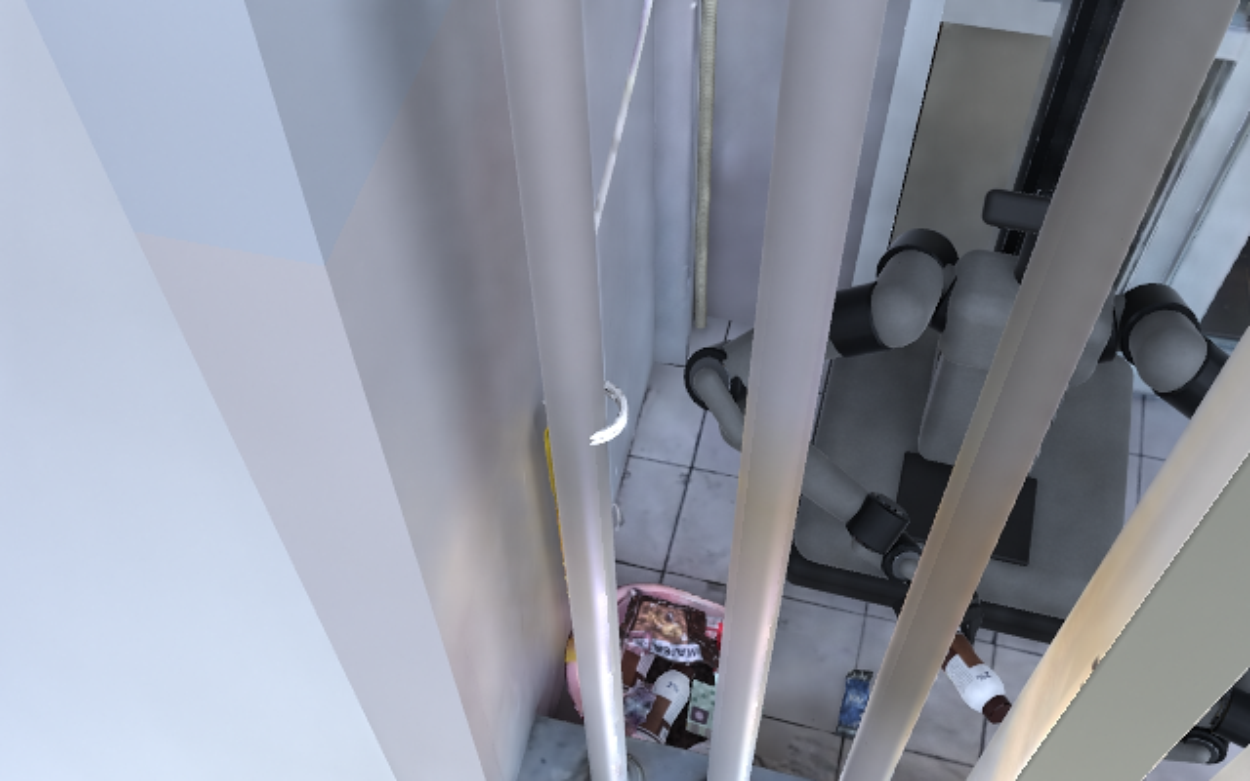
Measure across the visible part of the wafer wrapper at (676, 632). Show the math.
Actual size ≈ 14.8 cm
Opposite edges: (623, 620), (714, 641)
Apparent size = √((714 − 623)² + (641 − 620)²) = 93 px
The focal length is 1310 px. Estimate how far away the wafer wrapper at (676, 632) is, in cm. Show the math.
Depth = focal length × actual size ÷ apparent size = 1310 × 14.8 ÷ 93 = 208.5 cm
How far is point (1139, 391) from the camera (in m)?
2.267
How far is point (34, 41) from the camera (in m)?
2.322
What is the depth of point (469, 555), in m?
1.281
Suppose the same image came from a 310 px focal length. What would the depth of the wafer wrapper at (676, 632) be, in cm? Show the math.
Depth = focal length × actual size ÷ apparent size = 310 × 14.8 ÷ 93 = 49.3 cm
